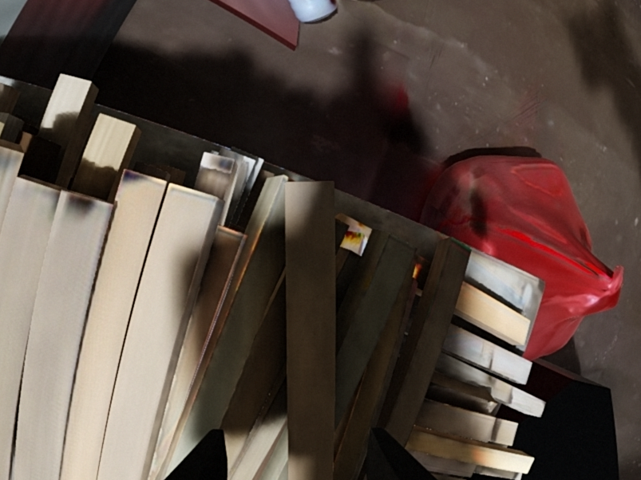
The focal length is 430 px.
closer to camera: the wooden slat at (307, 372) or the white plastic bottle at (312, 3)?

Between the white plastic bottle at (312, 3) and the wooden slat at (307, 372), the nearer to the camera turns out to be the wooden slat.

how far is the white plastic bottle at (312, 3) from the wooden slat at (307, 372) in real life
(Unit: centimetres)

The direct distance between the wooden slat at (307, 372) and the white plastic bottle at (312, 3) works out to 53.4 cm.

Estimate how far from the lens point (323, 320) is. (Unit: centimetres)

Looking through the camera, point (323, 320) is about 14.0 cm away.

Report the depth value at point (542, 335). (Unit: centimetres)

The photo places point (542, 335) at a depth of 46.0 cm.

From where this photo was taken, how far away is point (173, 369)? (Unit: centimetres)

Point (173, 369) appears at a camera distance of 13.3 cm.

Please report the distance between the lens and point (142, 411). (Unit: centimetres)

In camera coordinates, point (142, 411) has a depth of 12.5 cm.

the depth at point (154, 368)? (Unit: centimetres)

Point (154, 368) lies at roughly 12.5 cm from the camera.

